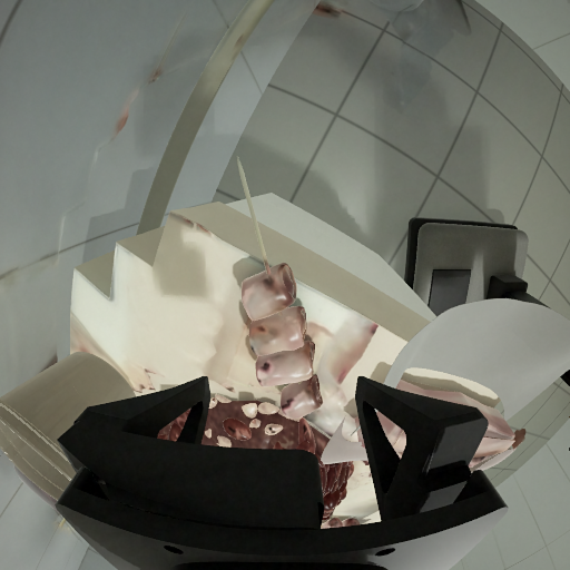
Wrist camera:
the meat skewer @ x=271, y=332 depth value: 22 cm
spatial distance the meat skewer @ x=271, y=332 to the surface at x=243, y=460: 17 cm
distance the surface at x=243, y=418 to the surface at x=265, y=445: 4 cm
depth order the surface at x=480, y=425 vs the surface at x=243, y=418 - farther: The surface at x=243, y=418
